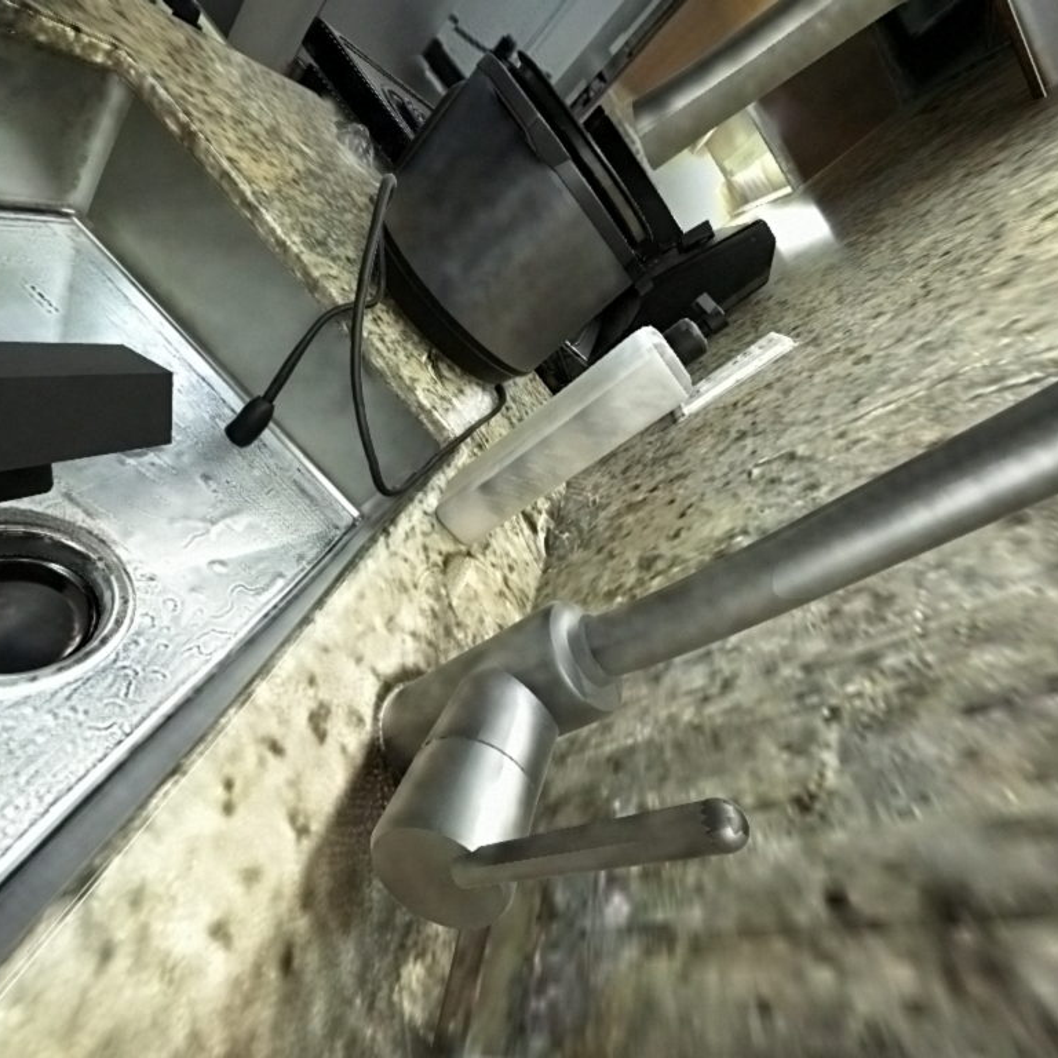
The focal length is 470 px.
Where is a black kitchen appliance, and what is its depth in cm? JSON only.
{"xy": [515, 188], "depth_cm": 38.0}
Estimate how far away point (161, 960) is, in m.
0.131
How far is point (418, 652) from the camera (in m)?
0.261
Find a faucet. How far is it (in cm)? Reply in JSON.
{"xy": [474, 792], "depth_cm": 13.4}
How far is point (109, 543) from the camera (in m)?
0.325
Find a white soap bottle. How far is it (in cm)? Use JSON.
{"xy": [575, 430], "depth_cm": 28.3}
